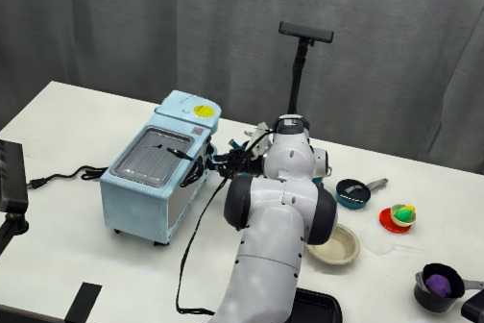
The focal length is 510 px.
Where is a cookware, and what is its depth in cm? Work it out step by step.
Position in the image: (350, 194)
Endpoints: (338, 183), (369, 199)
Apparent size = √((369 − 338)² + (199 − 183)²) = 35 px
Actual size ≈ 11.2 cm
Depth = focal length × actual size / apparent size = 510 × 11.2 / 35 = 163.2 cm
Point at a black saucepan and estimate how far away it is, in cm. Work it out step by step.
Position in the image: (421, 296)
Endpoints: (432, 263), (456, 301)
Apparent size = √((456 − 432)² + (301 − 263)²) = 45 px
Actual size ≈ 11.7 cm
Depth = focal length × actual size / apparent size = 510 × 11.7 / 45 = 132.6 cm
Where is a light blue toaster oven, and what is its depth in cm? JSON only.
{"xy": [124, 211], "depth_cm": 133.3}
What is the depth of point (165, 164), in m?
1.36
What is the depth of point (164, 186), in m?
1.29
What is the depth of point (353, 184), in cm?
165.2
